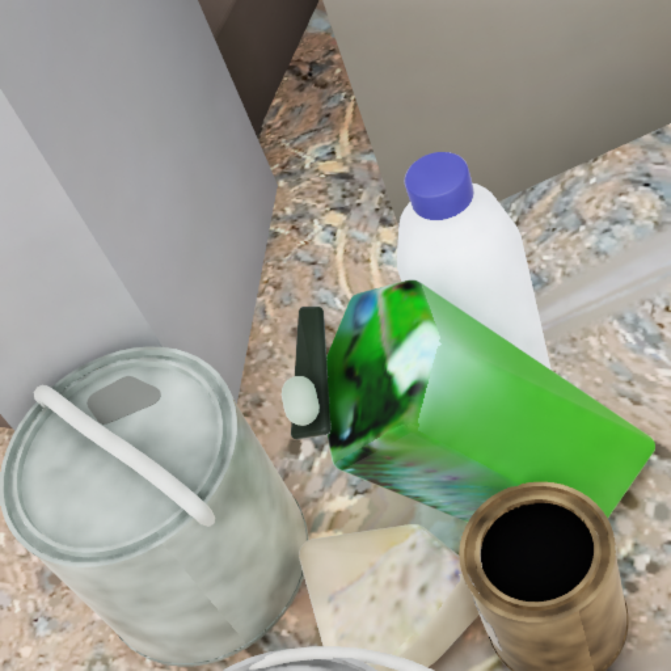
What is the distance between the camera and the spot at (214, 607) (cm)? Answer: Roughly 80.5 cm.
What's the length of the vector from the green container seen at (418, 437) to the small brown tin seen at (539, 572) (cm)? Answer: roughly 13.2 cm
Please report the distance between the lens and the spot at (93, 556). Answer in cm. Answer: It's 74.2 cm away.
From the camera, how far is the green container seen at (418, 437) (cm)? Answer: 69.0 cm.
